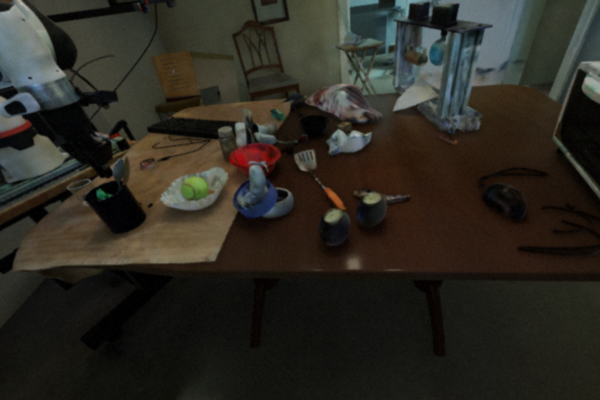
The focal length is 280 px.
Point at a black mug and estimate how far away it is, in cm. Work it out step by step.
Pixel: (119, 221)
Endpoints: (100, 184), (131, 230)
Size in pixels = sqrt((131 - 100)^2 + (230 - 184)^2) = 55 px
True size: about 12.4 cm
Distance = focal length * true size / size in pixels = 280 * 12.4 / 55 = 63.1 cm
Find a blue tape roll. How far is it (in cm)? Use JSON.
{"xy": [268, 203], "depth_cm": 58.4}
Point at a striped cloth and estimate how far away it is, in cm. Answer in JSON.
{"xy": [347, 111], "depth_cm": 96.0}
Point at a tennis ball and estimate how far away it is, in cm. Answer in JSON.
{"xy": [194, 189], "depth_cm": 66.0}
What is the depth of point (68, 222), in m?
0.69
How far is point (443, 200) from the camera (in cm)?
61.2
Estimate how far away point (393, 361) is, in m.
1.09
